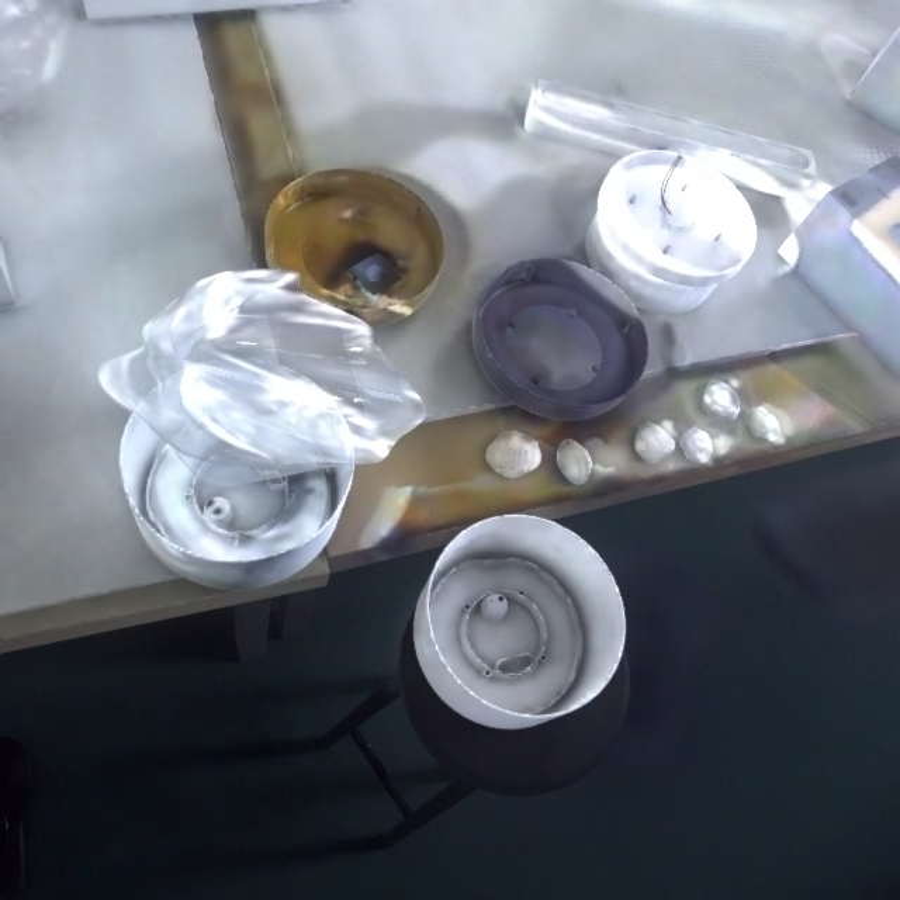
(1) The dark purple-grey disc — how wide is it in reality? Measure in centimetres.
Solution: 17.6
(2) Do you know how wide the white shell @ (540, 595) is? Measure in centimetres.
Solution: 18.6
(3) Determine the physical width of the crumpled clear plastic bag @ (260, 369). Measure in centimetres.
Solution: 16.9
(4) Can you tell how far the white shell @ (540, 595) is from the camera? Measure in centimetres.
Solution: 79.2
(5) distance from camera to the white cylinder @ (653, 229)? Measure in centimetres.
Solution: 85.8
